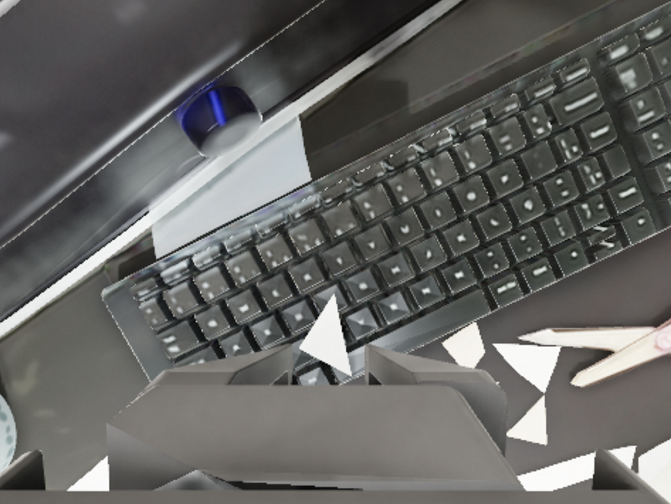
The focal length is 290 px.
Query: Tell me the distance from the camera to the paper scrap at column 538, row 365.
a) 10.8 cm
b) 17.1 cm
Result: b
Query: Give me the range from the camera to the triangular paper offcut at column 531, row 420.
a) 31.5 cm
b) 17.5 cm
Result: b
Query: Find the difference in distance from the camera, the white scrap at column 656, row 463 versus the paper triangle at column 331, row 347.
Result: 2.4 cm
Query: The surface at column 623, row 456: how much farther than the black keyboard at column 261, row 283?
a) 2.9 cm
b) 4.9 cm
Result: a
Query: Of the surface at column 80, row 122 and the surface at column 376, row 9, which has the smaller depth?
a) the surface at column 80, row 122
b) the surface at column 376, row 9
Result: a
